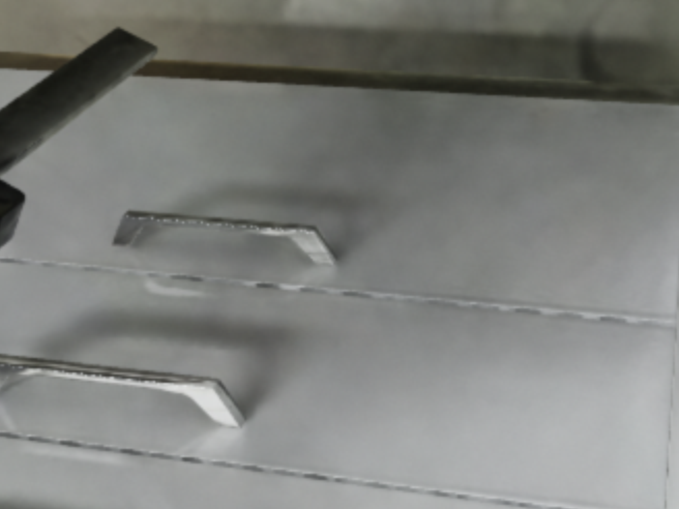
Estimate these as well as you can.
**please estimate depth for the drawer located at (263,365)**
28.7 inches

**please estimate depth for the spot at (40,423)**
27.2 inches

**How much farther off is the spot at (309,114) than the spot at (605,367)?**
15.5 inches

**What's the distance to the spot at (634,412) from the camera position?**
26.1 inches

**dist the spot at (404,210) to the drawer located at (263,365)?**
9.2 inches

